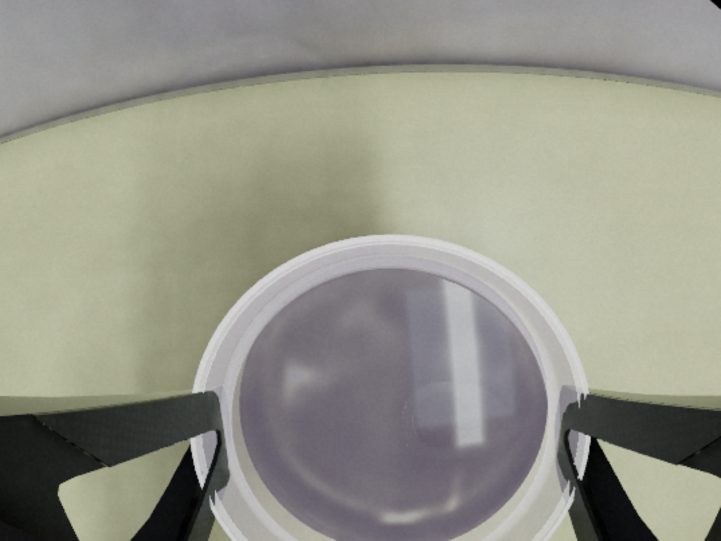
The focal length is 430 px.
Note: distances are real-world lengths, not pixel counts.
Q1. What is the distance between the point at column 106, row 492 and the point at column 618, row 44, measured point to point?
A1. 29.5 centimeters.

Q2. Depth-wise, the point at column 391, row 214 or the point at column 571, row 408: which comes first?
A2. The point at column 571, row 408.

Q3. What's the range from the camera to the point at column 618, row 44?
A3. 13.5 centimeters.

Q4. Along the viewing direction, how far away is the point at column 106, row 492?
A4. 15.2 centimeters.

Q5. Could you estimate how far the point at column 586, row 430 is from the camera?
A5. 7.3 centimeters.

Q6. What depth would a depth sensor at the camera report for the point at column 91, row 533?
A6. 15.0 centimeters.

